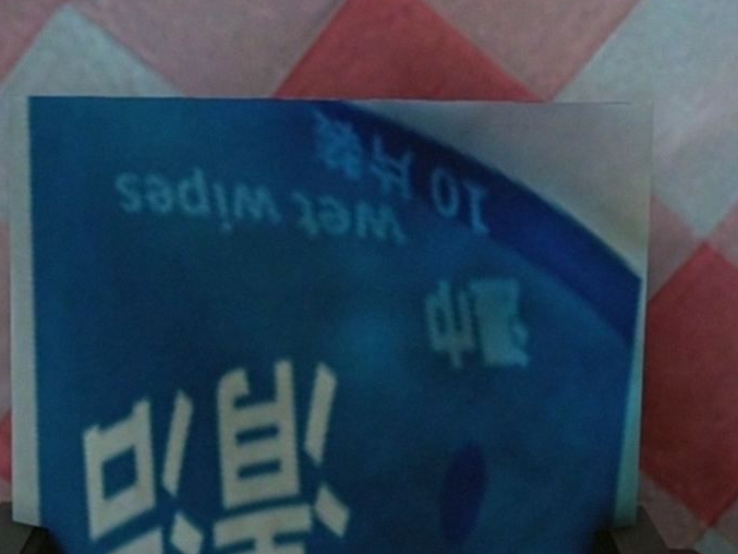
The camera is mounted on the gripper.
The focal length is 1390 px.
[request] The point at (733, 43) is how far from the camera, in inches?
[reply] Roughly 7.5 inches
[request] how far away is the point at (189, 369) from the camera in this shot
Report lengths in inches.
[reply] Roughly 5.3 inches
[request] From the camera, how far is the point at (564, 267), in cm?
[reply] Roughly 13.6 centimetres
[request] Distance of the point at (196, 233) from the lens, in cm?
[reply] Roughly 13.4 centimetres
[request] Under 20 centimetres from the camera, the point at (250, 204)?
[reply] Yep
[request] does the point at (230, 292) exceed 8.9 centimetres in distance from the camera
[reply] Yep
